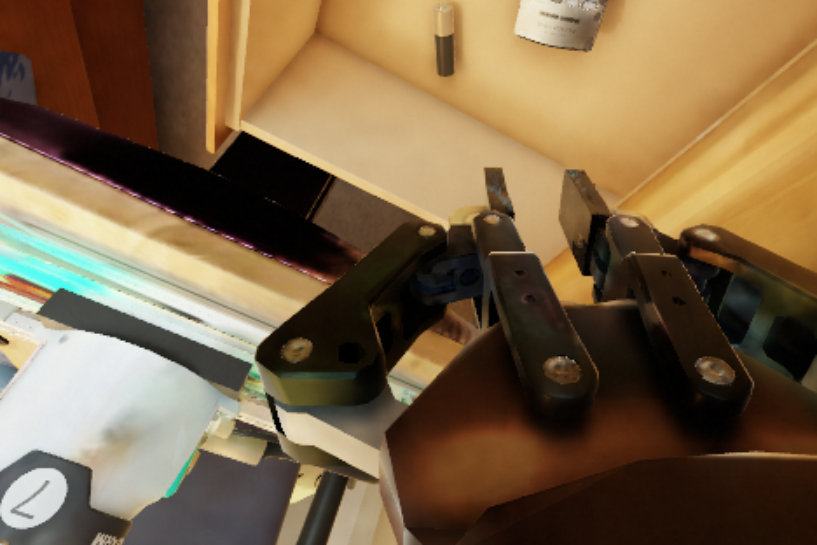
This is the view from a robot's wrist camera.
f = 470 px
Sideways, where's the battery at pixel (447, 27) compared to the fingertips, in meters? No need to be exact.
0.03 meters left, more or less.

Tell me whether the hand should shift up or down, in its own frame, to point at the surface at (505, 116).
To aim directly at the surface at (505, 116), the end effector must shift, in its own frame, down.

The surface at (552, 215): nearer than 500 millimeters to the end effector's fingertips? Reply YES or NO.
YES.

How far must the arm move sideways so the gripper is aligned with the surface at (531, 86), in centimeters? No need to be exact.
3 centimeters right to line up with the surface at (531, 86).

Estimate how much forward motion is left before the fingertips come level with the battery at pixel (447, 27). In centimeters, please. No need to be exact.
Looks like 19 centimeters.

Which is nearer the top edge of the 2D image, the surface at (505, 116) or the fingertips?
The surface at (505, 116) is closer to the top edge than the fingertips.

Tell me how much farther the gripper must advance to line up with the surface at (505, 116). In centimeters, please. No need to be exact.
22 centimeters.

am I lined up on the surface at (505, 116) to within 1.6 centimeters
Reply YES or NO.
NO.

